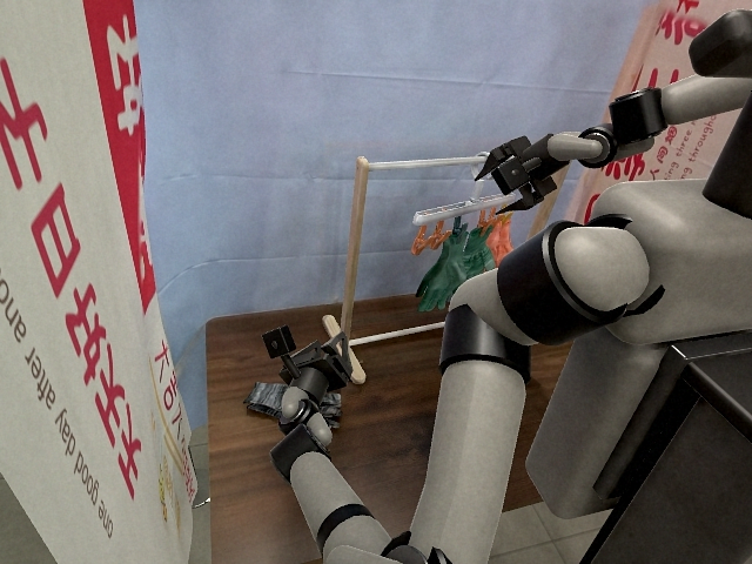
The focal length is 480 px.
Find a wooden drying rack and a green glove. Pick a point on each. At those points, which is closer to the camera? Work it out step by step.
Wooden drying rack: pixel (357, 215), depth ≈ 85.1 cm
Green glove: pixel (440, 277), depth ≈ 96.4 cm
Compare the depths: 85.1 < 96.4
Answer: wooden drying rack
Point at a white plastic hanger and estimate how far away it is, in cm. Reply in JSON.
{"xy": [494, 201], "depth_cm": 98.0}
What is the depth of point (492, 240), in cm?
105.2
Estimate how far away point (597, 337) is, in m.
0.49
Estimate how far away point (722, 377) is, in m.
0.41
